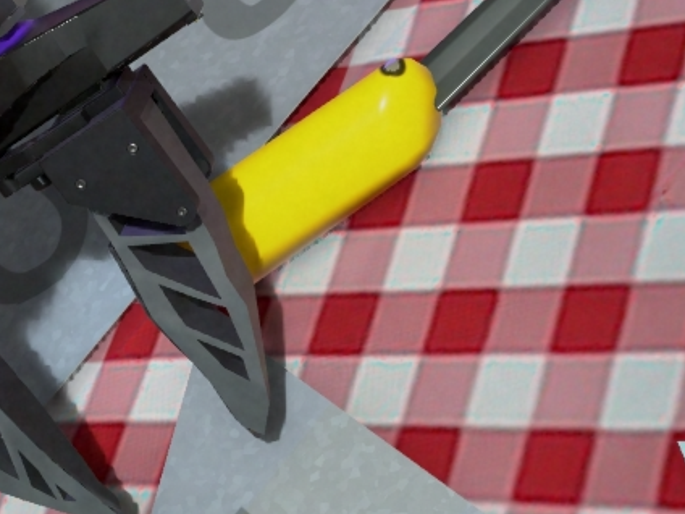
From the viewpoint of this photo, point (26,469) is 46.0cm away.
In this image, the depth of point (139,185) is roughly 41.9cm.
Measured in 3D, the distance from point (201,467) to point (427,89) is 12.2cm.
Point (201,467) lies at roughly 49.1cm from the camera.
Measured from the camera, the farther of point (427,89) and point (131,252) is point (427,89).
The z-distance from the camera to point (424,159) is 50.9cm.
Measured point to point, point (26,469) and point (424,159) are 14.0cm apart.
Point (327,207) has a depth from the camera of 50.8cm.
